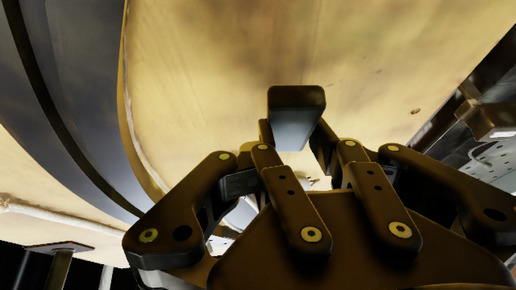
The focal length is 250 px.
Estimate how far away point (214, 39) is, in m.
0.15
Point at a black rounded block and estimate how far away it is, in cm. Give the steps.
Location: (293, 126)
Edges: (267, 118), (320, 118)
Span in the image = 320 − 267 = 53 px
Real span ≈ 3.0 cm
Distance from the camera = focal length × real span / span in the image = 250 × 3.0 / 53 = 14.2 cm
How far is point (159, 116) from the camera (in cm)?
20.3
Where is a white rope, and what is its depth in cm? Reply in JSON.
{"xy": [32, 209], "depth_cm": 30.3}
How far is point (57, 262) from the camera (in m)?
0.46
